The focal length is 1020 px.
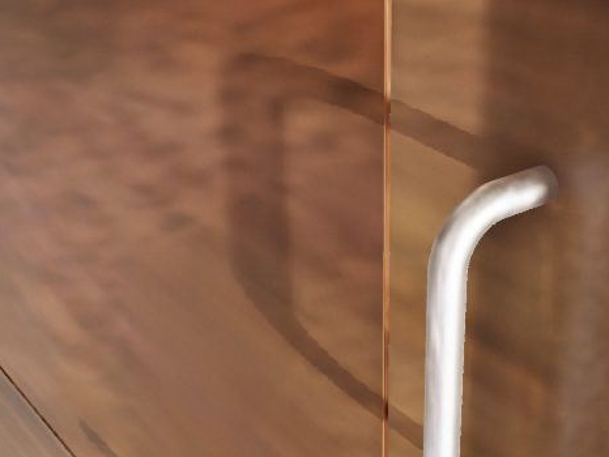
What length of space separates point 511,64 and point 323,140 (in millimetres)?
85

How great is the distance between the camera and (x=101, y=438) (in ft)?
1.886

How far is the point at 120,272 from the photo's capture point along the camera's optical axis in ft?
1.567

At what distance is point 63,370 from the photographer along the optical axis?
600 mm

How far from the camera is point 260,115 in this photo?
1.091ft

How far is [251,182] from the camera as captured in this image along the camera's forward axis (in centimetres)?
35.0

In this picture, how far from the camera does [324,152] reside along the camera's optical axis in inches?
12.07

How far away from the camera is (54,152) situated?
0.509 metres

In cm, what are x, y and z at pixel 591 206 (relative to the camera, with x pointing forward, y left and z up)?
(22.3, -6.4, 0.5)

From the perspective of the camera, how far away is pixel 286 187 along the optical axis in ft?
1.085

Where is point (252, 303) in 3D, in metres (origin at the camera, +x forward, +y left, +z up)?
(0.374, 0.019, -0.028)

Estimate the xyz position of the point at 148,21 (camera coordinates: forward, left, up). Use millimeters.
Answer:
(382, 58, 77)

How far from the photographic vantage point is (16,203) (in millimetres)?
586

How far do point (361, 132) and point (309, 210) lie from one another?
1.72 inches

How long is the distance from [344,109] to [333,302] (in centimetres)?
6.7
